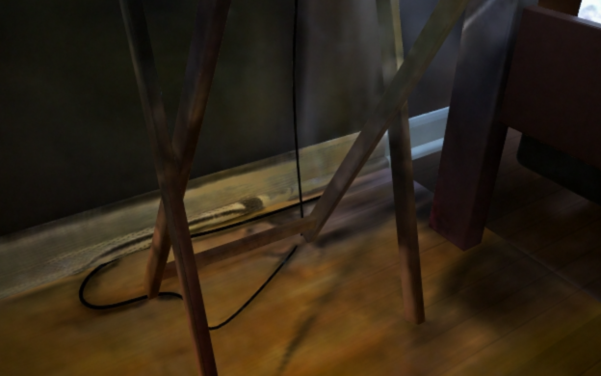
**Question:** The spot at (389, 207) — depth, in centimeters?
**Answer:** roughly 121 cm

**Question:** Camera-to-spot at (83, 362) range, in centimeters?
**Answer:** roughly 84 cm

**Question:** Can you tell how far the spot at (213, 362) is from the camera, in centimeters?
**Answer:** roughly 73 cm

